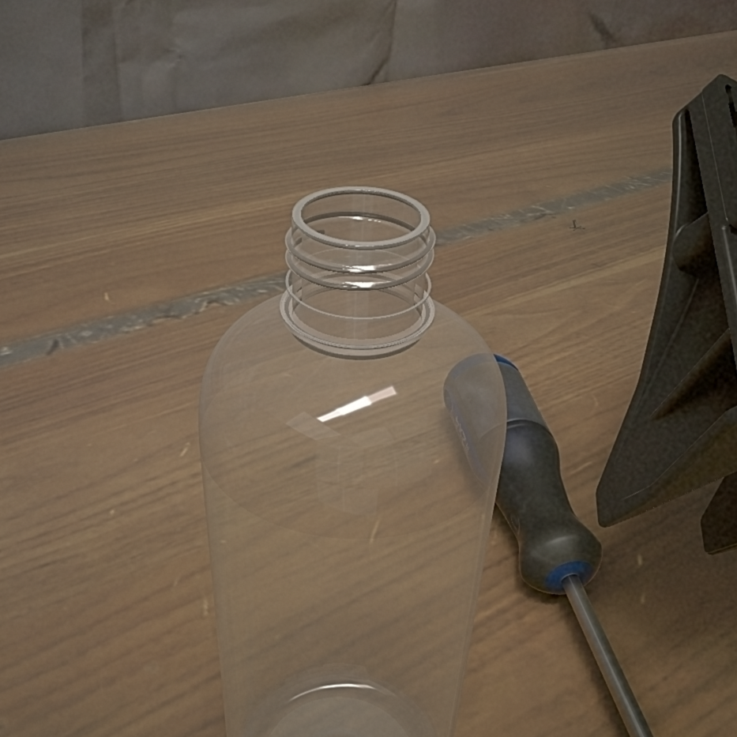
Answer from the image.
> What is the distance between the camera and the clear bottle at (395, 489) (millimeters)?
Measured from the camera, the clear bottle at (395, 489) is 153mm away.
> What is the distance between the camera and pixel (603, 600) (millimeters)?
Measured from the camera, pixel (603, 600) is 307mm away.
> What is the distance between the camera and the screwdriver at (534, 512) (millimeters)?
Measured from the camera, the screwdriver at (534, 512) is 307mm away.
> What is the distance between the camera and pixel (227, 8) (millimeters)?
Measured from the camera, pixel (227, 8) is 664mm away.
> What is the distance between the camera and pixel (61, 703) (millimeters)?
Measured from the camera, pixel (61, 703) is 266mm away.
> What is the distance between the camera and pixel (75, 257) (millimeters)?
Measured from the camera, pixel (75, 257) is 493mm away.
> Say the depth of pixel (120, 506). I need it in millimeters.
In camera coordinates, pixel (120, 506) has a depth of 335mm.
